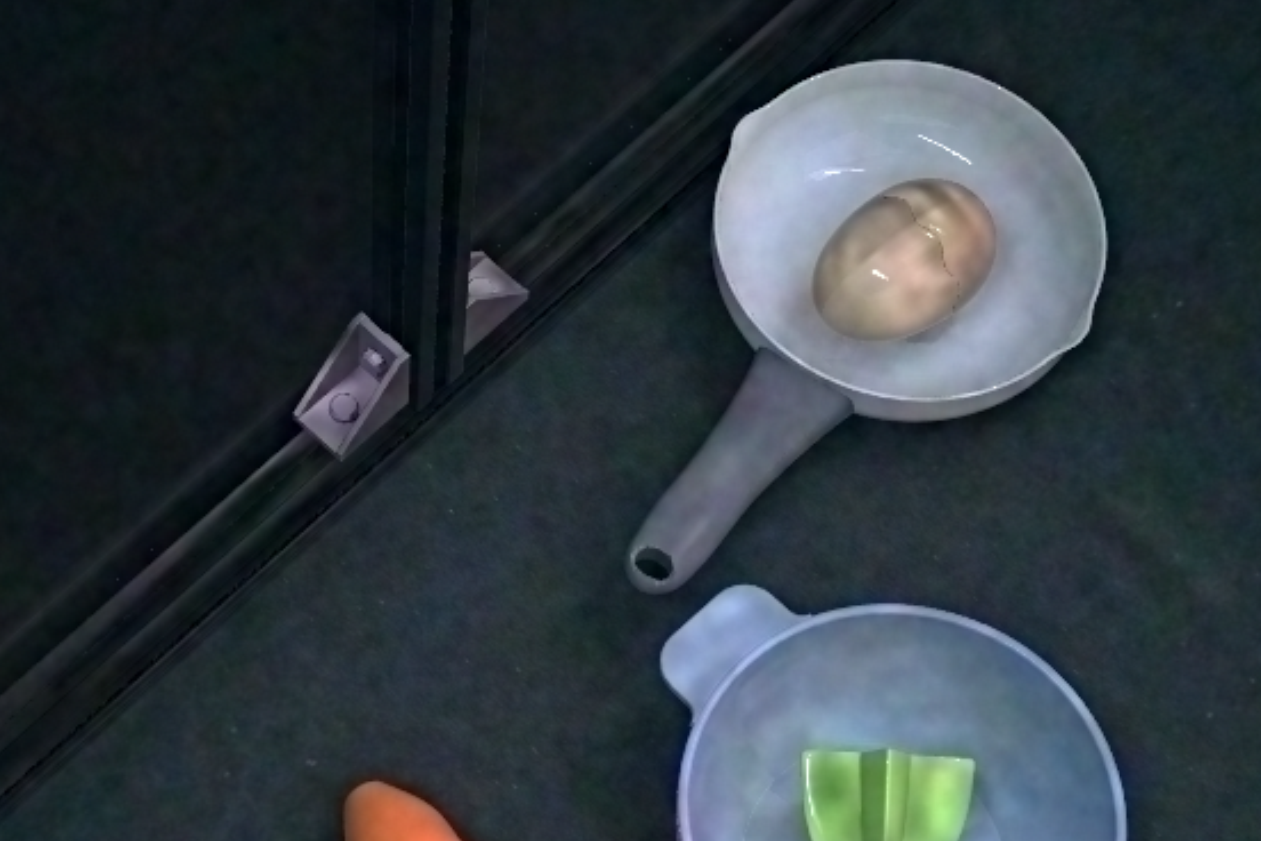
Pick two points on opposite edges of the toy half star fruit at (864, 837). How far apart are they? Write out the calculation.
Physical size: about 4.0 cm
Endpoints: (811, 839), (959, 835)
Size in pixels = sqrt((959 - 811)^2 + (839 - 835)^2) = 148 px
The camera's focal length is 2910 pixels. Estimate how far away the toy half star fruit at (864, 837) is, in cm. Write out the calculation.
Distance = focal length * physical size / size in pixels = 2910 * 4.0 / 148 = 78.6 cm
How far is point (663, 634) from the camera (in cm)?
84.6
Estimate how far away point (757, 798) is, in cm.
82.3
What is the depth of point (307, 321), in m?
0.804
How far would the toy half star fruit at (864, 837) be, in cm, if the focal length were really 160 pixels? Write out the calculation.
Distance = focal length * physical size / size in pixels = 160 * 4.0 / 148 = 4.3 cm
